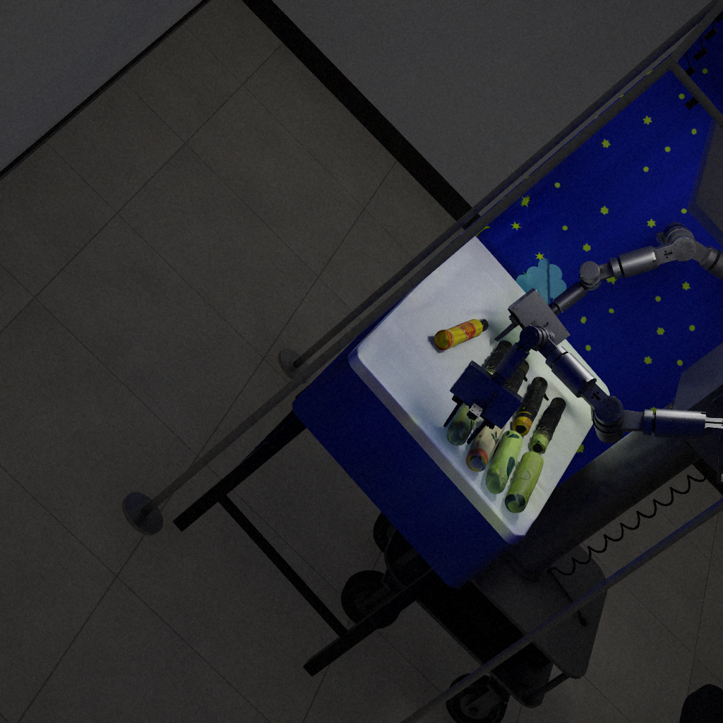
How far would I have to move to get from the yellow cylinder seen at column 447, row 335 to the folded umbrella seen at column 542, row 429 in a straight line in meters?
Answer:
Straight line: 0.35m.
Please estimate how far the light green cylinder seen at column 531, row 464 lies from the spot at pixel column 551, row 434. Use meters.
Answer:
Approximately 0.22m.
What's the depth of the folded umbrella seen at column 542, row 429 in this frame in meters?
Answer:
The folded umbrella seen at column 542, row 429 sits about 4.79m away.
